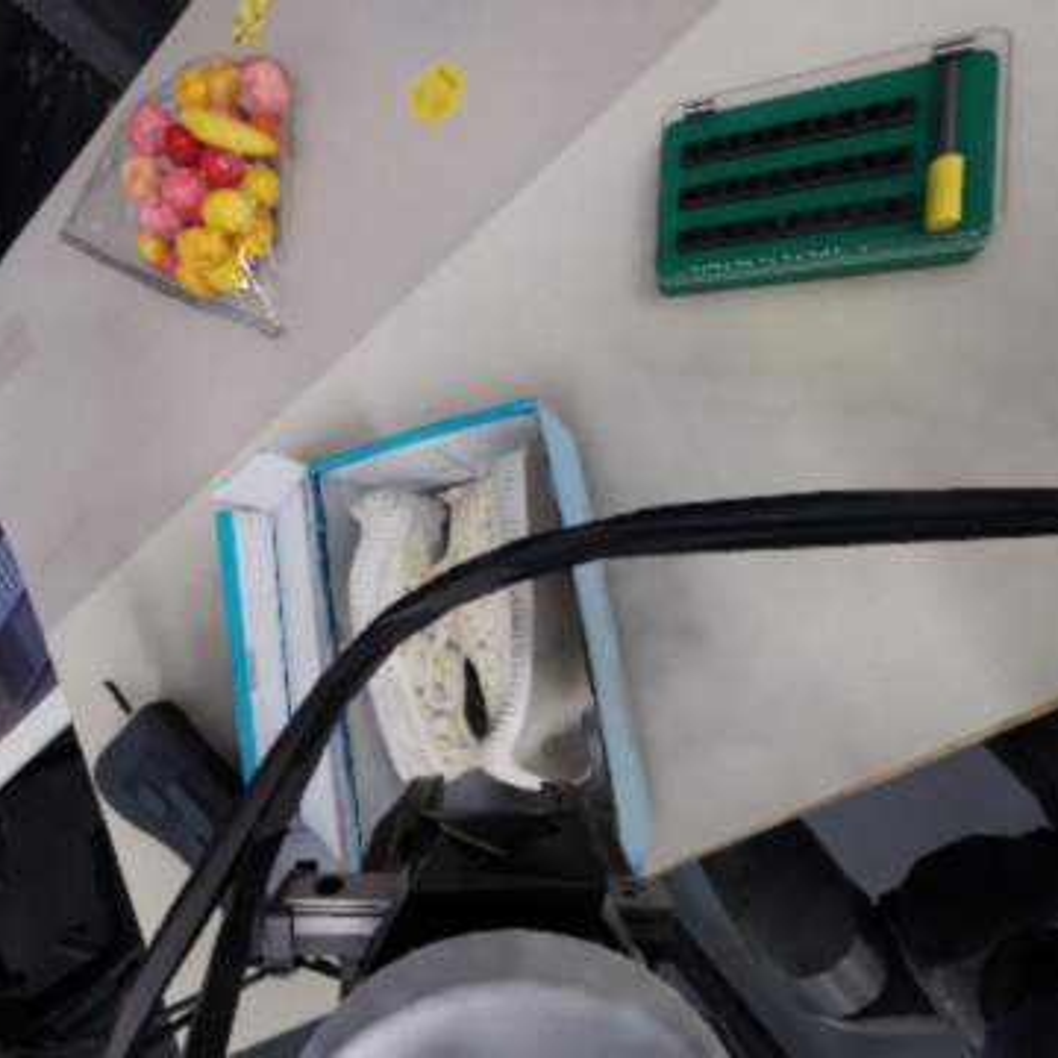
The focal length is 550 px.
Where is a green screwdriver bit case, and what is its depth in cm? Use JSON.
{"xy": [927, 198], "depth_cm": 25.9}
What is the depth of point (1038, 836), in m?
0.375
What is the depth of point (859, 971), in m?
0.383
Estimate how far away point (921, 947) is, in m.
0.350
